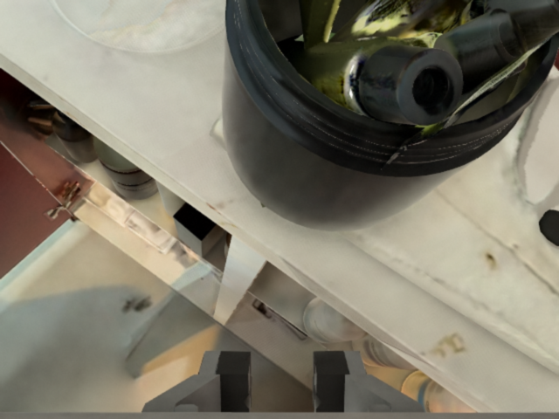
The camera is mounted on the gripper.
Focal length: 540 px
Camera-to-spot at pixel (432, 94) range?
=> about 14.8cm
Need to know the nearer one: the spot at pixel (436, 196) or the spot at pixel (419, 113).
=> the spot at pixel (419, 113)
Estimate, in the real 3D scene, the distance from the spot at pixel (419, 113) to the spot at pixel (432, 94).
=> about 1.0cm
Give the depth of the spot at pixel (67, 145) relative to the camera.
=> about 94.8cm
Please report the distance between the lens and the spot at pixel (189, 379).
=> about 14.9cm
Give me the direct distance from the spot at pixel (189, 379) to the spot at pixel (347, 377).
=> about 4.4cm
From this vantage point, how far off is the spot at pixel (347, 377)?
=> about 15.1cm
